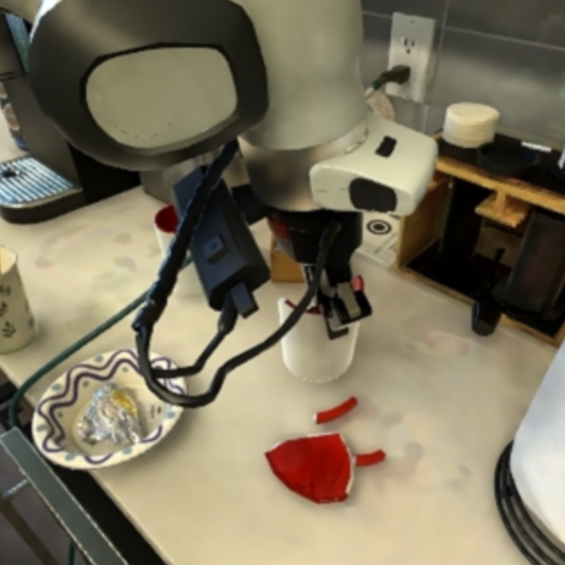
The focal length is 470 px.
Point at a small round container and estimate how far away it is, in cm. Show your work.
Position in the image: (467, 120)
Edge pixels: (445, 120), (494, 130)
Apparent size = √((494 − 445)² + (130 − 120)²) = 50 px
Real size ≈ 6.1 cm
Depth = focal length × real size / apparent size = 470 × 6.1 / 50 = 57.3 cm
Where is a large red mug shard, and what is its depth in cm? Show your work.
Position in the image: (324, 470)
Edge pixels: (276, 475), (353, 464)
Apparent size = √((353 − 276)² + (475 − 464)²) = 78 px
Real size ≈ 7.6 cm
Depth = focal length × real size / apparent size = 470 × 7.6 / 78 = 45.8 cm
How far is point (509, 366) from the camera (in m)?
0.58
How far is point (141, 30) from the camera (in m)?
0.21
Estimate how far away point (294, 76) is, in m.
0.25
